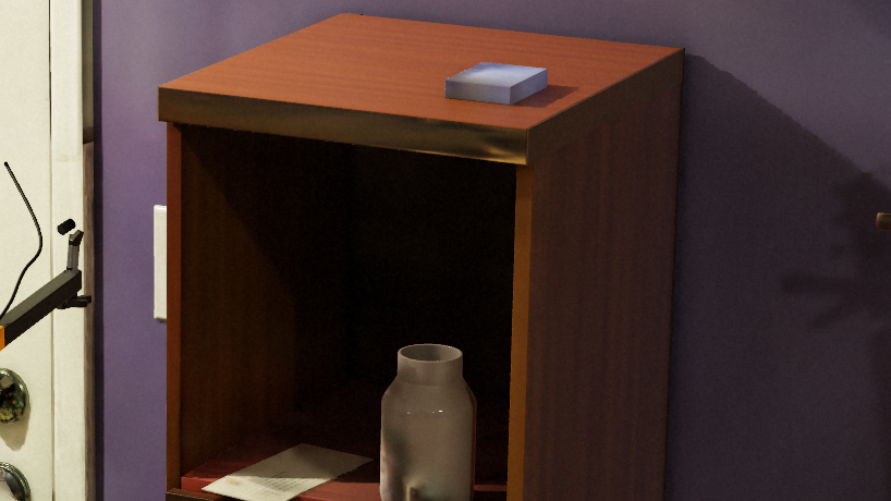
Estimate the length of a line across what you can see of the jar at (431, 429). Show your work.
True span ≈ 8.7 cm
Endpoints: (381, 428), (475, 430)
Span in pixels = √((475 - 381)² + (430 - 428)²) = 94 px
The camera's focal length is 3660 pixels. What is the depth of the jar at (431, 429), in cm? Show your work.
Distance = focal length · true span / span in pixels = 3660 · 8.7 / 94 = 338.7 cm
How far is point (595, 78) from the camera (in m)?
3.412
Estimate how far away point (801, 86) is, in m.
3.536
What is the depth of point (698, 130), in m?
3.592
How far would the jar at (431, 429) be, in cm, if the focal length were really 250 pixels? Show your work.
Distance = focal length · true span / span in pixels = 250 · 8.7 / 94 = 23.1 cm
